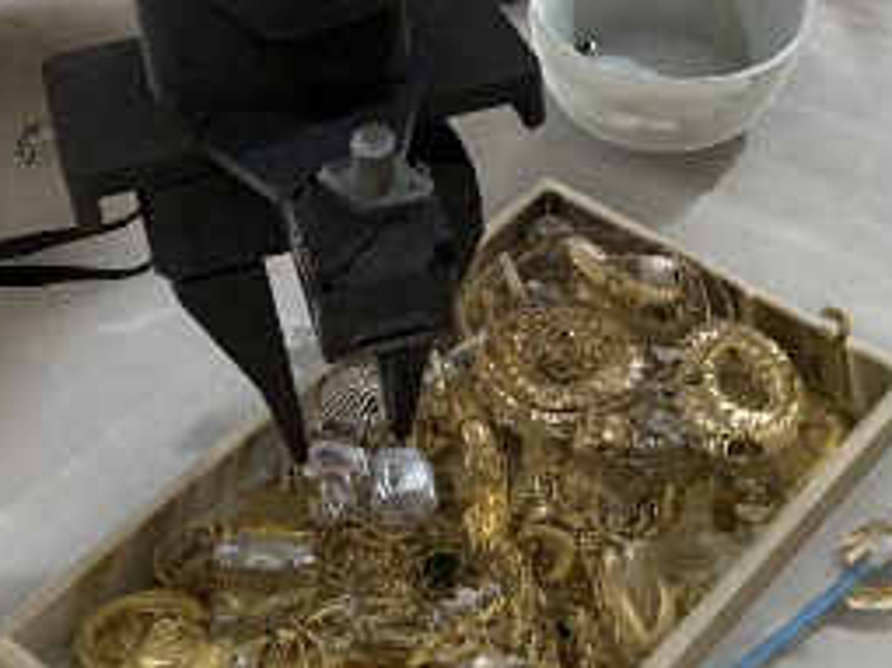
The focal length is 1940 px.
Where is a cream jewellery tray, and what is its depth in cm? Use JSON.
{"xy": [246, 463], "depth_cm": 49.3}
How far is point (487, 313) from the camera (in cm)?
51.9
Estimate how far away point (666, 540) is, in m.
0.485
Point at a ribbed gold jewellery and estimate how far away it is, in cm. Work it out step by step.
Location: (774, 421)
Endpoints: (679, 365), (797, 424)
Size in the image = sqrt((797 - 679)^2 + (424 - 365)^2) = 132 px
Actual size: about 3.4 cm
Depth = focal length * actual size / size in the image = 1940 * 3.4 / 132 = 50.0 cm
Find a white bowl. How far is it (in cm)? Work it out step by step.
Location: (732, 26)
Endpoints: (531, 34), (803, 34)
Size in the image = 803 - 531 = 272 px
Actual size: about 8.4 cm
Depth = focal length * actual size / size in the image = 1940 * 8.4 / 272 = 59.9 cm
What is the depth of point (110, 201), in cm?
58.1
